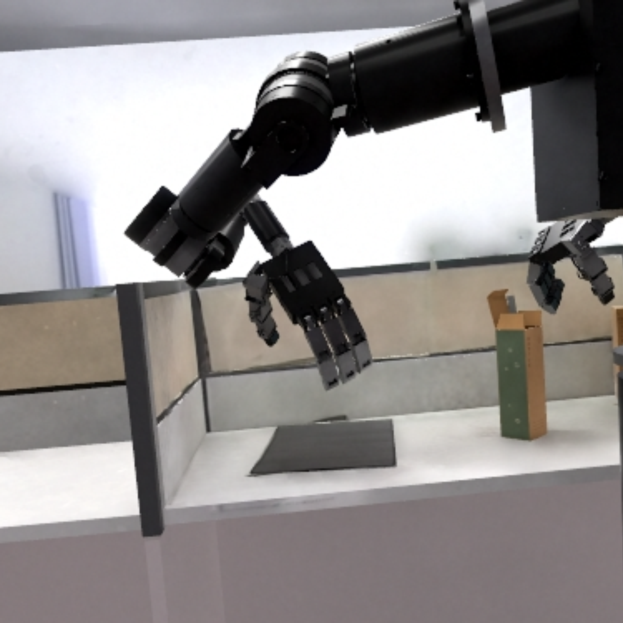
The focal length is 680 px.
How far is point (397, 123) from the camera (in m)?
0.785
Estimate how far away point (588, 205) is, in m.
0.710
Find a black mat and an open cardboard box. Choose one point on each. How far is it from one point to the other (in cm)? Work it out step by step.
Black mat: at (336, 437), depth ≈ 138.8 cm
Open cardboard box: at (529, 417), depth ≈ 126.6 cm
Gap across the image ≈ 36.0 cm
Depth gap = 138.8 - 126.6 = 12.2 cm
Total distance = sqrt(gap across the image^2 + depth gap^2) = sqrt(36.0^2 + 12.2^2) = 38.0 cm
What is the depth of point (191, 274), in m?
1.021
